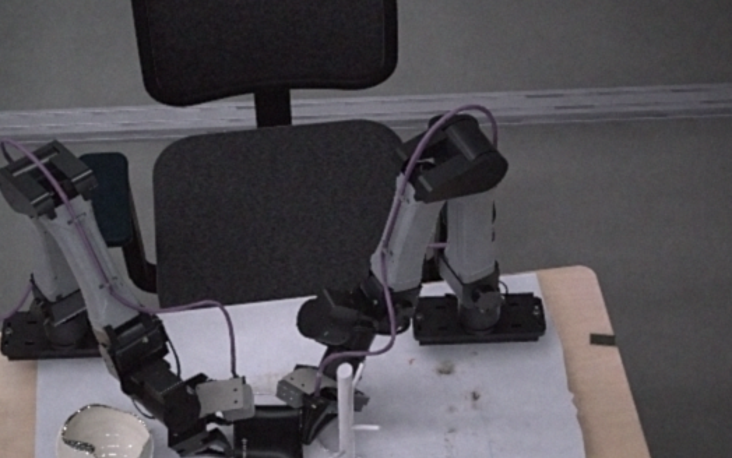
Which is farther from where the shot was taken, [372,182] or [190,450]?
[372,182]

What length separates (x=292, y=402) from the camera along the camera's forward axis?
7.199ft

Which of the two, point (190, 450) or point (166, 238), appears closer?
point (190, 450)

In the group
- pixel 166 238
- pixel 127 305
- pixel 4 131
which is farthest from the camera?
pixel 4 131

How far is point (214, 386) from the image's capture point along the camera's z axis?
2196mm

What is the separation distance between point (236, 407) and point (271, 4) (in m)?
0.94

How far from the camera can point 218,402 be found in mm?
2177

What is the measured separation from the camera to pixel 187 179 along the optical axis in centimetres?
292.6

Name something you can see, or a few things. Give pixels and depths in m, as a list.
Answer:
- white bowl (125, 453): 2.288 m

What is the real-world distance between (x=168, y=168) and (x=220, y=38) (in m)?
0.27

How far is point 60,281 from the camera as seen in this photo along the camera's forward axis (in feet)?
7.32

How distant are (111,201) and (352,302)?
0.55 m

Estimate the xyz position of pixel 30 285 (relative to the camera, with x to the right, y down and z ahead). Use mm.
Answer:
(-483, 81, 2277)

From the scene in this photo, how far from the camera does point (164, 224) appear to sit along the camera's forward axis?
9.382 ft

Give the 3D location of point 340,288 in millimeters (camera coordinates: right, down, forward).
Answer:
(-45, 103, 2751)

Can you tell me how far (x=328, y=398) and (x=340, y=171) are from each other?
77.4cm

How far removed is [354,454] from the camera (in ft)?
7.26

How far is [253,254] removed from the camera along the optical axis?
9.195ft
